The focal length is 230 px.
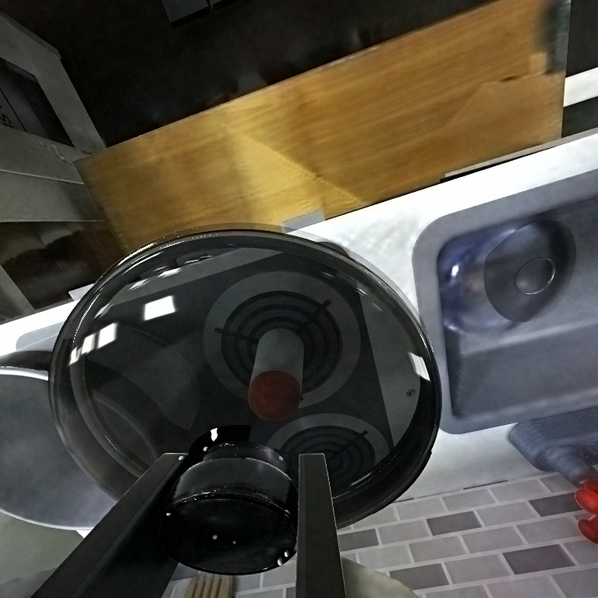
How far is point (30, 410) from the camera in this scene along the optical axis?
0.17 m

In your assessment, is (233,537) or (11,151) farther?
(11,151)

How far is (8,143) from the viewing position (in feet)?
1.79

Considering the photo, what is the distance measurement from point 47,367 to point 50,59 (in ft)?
4.01

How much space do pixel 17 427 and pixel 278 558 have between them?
22.2 cm

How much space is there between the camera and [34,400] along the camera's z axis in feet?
0.55

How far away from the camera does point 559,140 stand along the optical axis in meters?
0.29

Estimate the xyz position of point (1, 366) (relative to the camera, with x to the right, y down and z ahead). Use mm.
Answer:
(-140, 31, 107)

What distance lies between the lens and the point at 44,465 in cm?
16.2

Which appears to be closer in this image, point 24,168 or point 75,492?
point 75,492

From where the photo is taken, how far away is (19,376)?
15.3 centimetres

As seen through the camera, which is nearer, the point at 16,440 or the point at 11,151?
the point at 16,440

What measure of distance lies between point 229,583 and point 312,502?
0.920ft

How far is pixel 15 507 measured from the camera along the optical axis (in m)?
0.14

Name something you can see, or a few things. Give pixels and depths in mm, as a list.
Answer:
- lid (288, 324): 48 mm

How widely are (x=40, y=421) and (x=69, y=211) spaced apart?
74.0 cm

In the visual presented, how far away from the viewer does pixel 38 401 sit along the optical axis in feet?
0.56

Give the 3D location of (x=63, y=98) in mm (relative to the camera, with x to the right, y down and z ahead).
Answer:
(-763, -651, 735)
